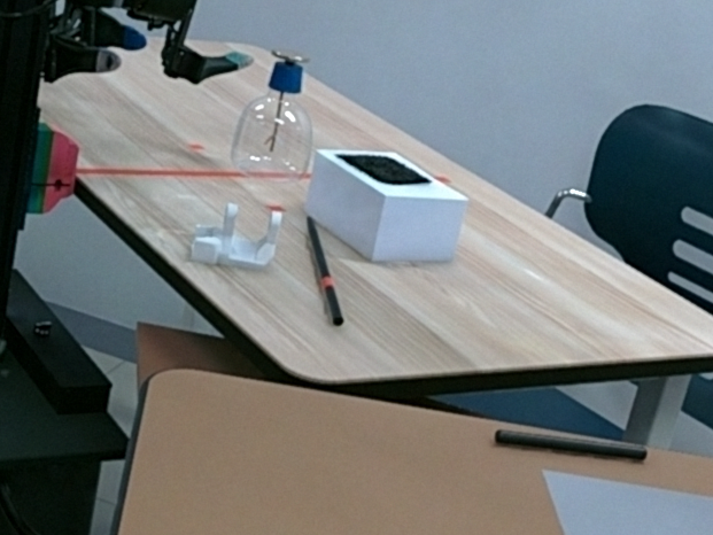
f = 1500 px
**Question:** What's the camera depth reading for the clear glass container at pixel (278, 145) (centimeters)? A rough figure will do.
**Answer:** 180 cm

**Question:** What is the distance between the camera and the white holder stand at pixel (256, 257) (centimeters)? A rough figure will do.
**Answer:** 154 cm

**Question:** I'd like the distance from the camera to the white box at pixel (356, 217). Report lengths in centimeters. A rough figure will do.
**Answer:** 166 cm

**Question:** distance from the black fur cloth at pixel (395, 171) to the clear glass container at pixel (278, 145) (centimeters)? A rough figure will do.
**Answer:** 18 cm

